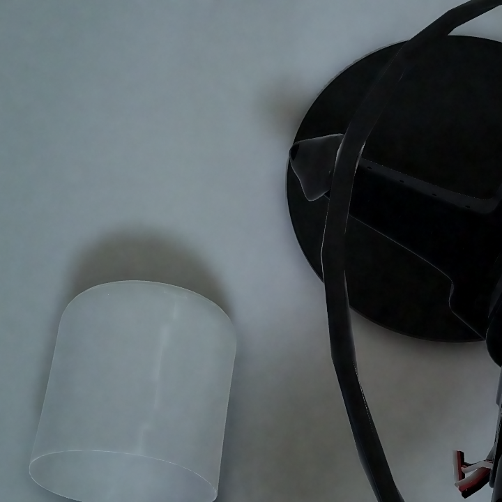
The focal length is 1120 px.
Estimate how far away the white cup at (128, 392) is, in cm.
32.8
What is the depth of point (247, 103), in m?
0.421
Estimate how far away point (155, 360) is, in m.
0.324
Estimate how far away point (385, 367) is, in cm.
38.4
